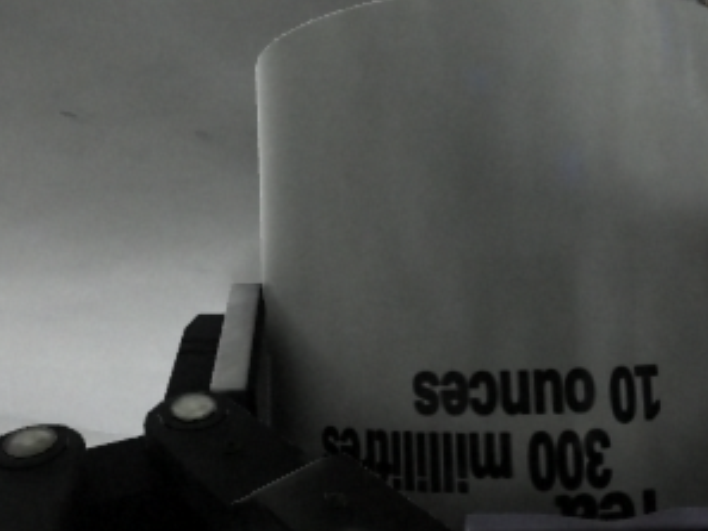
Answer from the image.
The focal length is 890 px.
Q1. How much farther away does pixel (134,341) sit than pixel (358,113)?
A1. 38.5 centimeters

Q2. Any idea how far pixel (358,113) is from pixel (134,341)?
A2. 41.0 centimeters

Q3. please estimate depth for pixel (139,22)
A3. 22.4 centimeters

